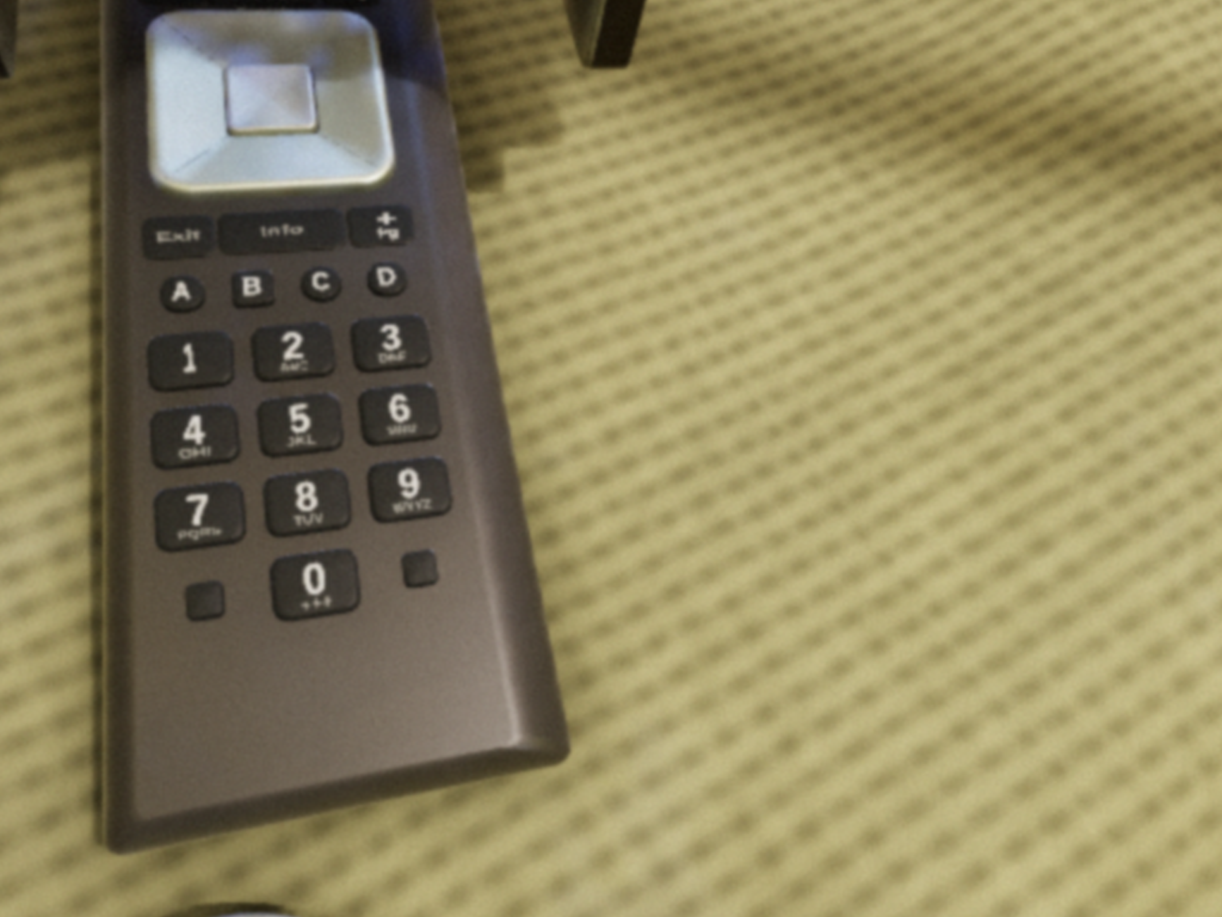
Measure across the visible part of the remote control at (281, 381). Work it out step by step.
True size: about 5.2 cm
Endpoints: (102, 382), (500, 380)
Size in pixels = sqrt((500 - 102)^2 + (382 - 380)^2) = 398 px
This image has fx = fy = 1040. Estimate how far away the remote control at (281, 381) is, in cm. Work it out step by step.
Distance from the camera = focal length * true size / size in pixels = 1040 * 5.2 / 398 = 13.6 cm
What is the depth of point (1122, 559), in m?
0.167
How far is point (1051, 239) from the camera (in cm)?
19.8
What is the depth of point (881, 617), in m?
0.162
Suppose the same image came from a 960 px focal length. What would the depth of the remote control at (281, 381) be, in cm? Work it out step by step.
Distance from the camera = focal length * true size / size in pixels = 960 * 5.2 / 398 = 12.5 cm
